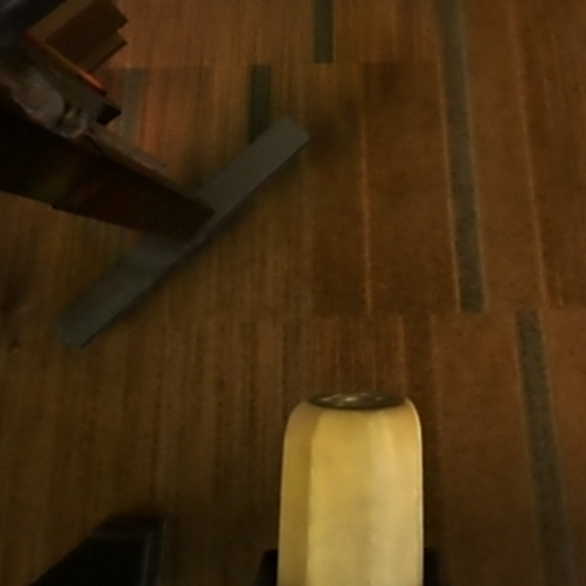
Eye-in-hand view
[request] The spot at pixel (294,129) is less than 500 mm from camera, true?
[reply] nope
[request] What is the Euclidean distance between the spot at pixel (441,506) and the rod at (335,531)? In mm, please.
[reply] about 904 mm
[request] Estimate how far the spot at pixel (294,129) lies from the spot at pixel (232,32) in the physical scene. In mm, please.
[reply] about 329 mm
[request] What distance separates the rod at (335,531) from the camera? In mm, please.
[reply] about 121 mm
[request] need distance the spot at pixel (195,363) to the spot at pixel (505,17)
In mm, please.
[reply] about 980 mm
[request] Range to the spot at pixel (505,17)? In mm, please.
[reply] about 887 mm
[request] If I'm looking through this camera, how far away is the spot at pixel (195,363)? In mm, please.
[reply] about 1008 mm
